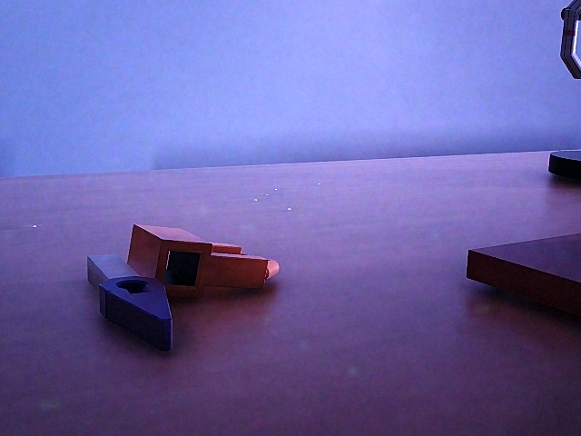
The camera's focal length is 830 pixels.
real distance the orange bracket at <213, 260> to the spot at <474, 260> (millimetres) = 71
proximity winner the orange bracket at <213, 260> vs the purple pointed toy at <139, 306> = purple pointed toy
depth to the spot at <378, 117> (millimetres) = 2177
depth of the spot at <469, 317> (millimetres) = 202
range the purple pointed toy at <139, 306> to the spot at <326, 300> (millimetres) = 54
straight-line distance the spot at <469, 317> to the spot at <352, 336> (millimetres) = 34
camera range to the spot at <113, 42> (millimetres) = 1787
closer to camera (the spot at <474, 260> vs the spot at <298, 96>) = spot at <474, 260>
